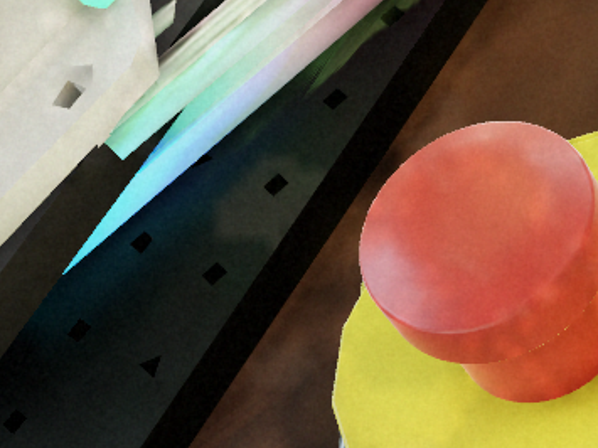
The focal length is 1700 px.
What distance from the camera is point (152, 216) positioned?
0.405m

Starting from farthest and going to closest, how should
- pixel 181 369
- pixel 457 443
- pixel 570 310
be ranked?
pixel 181 369, pixel 457 443, pixel 570 310

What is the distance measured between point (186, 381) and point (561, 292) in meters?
0.139

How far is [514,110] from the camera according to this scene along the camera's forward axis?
1.275ft

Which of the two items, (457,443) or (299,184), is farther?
(299,184)

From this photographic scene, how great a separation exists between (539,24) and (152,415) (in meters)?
0.128

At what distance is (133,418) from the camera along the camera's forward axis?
1.223 ft

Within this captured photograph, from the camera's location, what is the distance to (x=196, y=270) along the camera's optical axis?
0.389 metres

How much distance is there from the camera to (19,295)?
38.7cm

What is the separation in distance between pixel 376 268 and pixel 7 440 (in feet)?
0.496

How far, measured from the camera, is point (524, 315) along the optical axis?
25.0 cm

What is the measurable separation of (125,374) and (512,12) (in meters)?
0.125

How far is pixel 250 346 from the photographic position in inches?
15.10

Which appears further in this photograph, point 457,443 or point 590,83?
point 590,83

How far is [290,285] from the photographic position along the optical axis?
0.388 m

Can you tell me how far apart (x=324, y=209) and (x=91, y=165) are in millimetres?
54

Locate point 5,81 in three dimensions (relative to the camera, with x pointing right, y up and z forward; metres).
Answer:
(-0.069, 0.033, 0.398)

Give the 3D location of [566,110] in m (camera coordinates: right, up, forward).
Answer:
(0.060, 0.025, 0.381)

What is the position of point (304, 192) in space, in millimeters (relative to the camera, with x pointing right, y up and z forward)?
(1, 7, 387)

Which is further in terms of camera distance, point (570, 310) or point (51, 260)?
point (51, 260)

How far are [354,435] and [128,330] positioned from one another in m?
0.111

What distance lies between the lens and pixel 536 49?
0.396 m

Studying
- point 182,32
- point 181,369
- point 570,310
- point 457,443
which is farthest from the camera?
point 182,32
